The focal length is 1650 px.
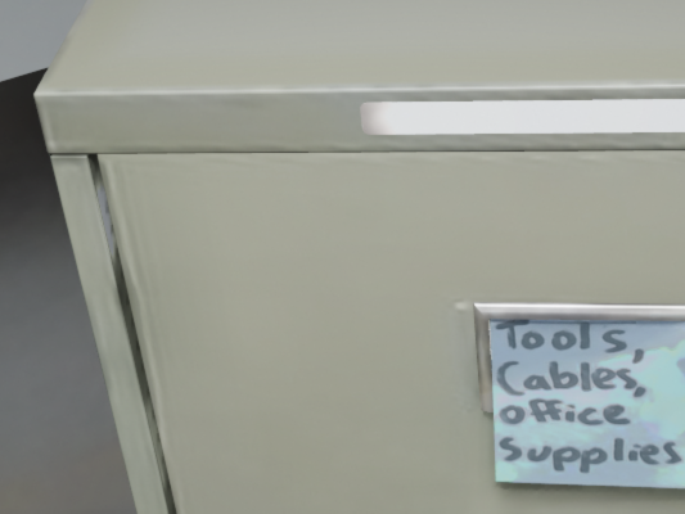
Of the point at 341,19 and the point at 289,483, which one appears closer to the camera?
the point at 341,19

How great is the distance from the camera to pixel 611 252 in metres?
0.583

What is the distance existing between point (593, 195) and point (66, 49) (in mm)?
198

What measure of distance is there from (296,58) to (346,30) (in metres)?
0.025

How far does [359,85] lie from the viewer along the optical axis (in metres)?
0.559

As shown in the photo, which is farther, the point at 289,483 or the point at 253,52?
the point at 289,483

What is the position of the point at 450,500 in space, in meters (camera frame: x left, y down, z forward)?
(-0.044, 0.098, 0.668)

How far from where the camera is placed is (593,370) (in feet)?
2.010

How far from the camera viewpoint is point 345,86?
559 mm

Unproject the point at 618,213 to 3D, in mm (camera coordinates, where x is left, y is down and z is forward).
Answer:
(-96, -15, 573)

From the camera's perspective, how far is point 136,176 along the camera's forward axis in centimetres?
59.3

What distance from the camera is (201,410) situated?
658mm

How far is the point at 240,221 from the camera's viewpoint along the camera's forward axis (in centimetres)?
59.8

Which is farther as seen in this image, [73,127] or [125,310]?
[125,310]

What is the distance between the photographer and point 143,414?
0.663m

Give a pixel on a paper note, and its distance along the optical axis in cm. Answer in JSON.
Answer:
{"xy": [611, 379], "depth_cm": 61.4}

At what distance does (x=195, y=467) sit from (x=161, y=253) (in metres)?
0.109

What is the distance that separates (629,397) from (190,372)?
0.169m
